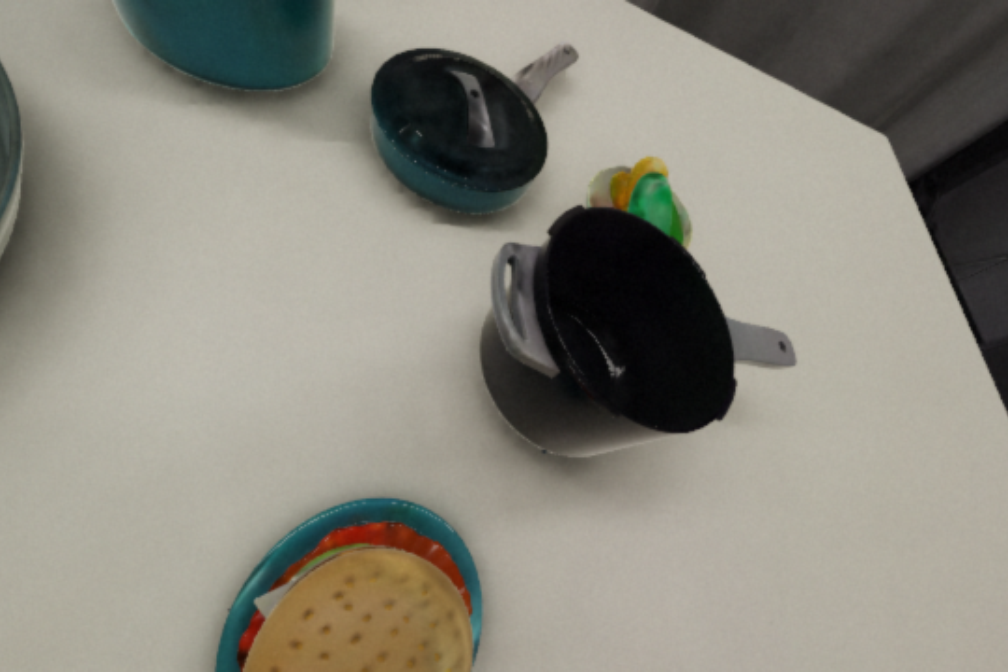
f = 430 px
[request] The black pot at (596,378) less wide than 7 cm?
A: Yes B: No
[reply] B
[request] Quick one: depth of the black pot at (596,378)?
A: 27.3 cm B: 12.7 cm
[reply] A
